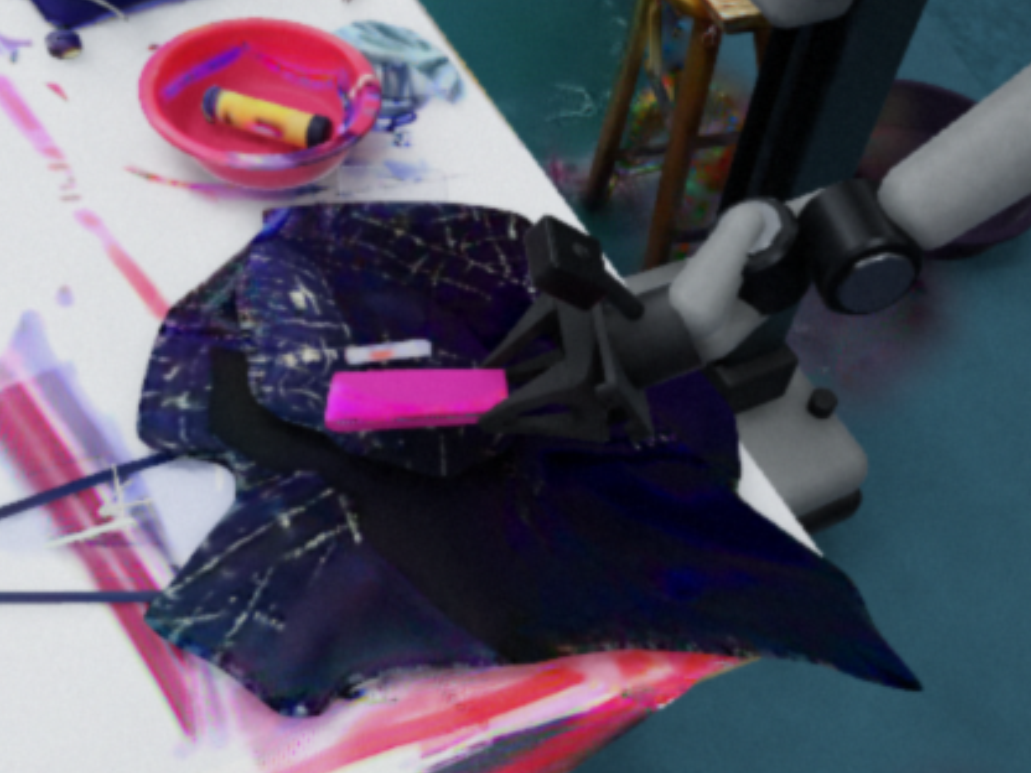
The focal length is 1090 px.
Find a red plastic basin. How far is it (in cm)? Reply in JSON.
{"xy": [179, 65], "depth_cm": 88.2}
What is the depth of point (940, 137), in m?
0.61
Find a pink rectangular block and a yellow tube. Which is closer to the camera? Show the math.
Pink rectangular block: pixel (459, 405), depth ≈ 67.8 cm
Yellow tube: pixel (251, 110), depth ≈ 87.9 cm
Depths: 67.8 < 87.9
Answer: pink rectangular block
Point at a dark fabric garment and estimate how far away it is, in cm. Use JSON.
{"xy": [397, 568], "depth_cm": 67.8}
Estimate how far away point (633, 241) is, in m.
2.01
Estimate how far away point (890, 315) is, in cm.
201.1
